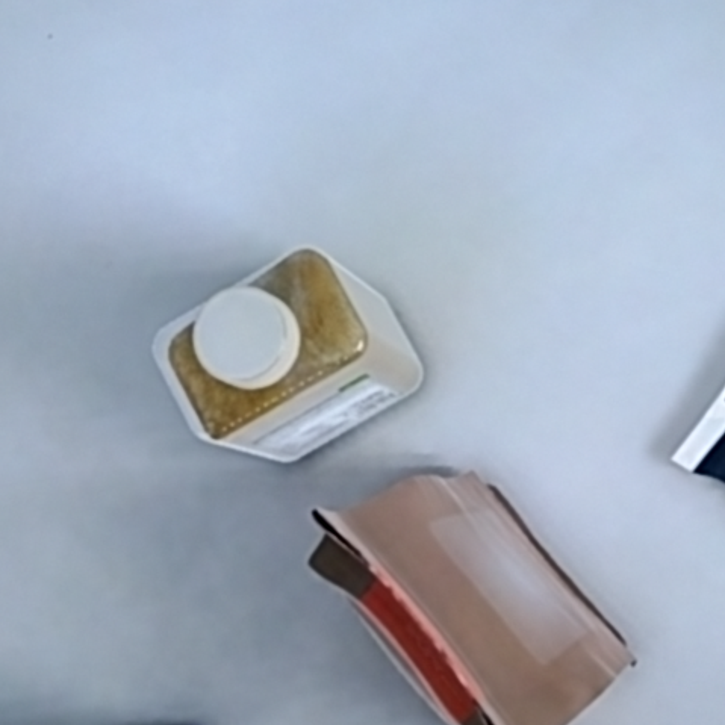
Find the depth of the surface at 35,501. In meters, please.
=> 0.953 m.
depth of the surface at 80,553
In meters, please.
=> 0.945 m.
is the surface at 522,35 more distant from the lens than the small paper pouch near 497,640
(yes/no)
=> Yes.
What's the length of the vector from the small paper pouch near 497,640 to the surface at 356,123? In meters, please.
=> 0.287 m.
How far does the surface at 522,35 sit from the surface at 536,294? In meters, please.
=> 0.127 m.
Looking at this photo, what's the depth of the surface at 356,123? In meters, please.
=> 0.940 m.
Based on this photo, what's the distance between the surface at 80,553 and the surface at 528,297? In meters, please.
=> 0.251 m.
